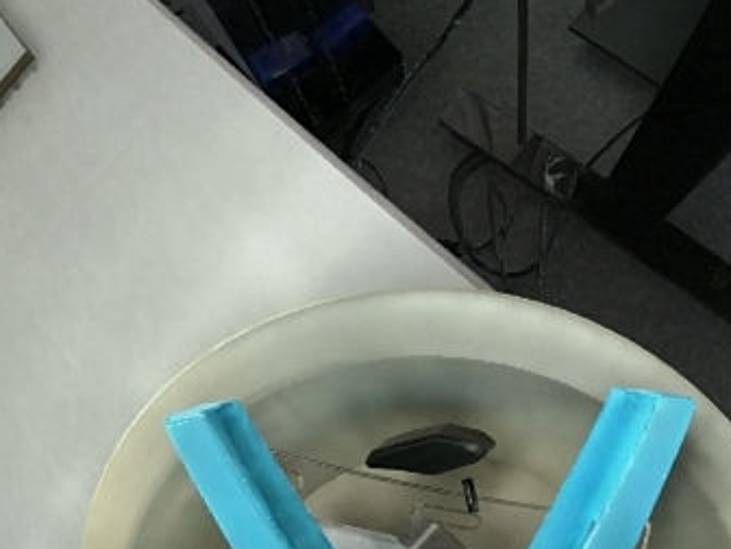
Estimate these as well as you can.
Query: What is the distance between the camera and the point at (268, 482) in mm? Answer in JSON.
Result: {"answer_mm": 102}
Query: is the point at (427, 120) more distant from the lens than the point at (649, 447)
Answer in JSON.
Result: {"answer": true}
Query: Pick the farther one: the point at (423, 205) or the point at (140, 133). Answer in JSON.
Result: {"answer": "point at (423, 205)"}
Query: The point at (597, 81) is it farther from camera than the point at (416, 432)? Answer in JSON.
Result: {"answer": true}
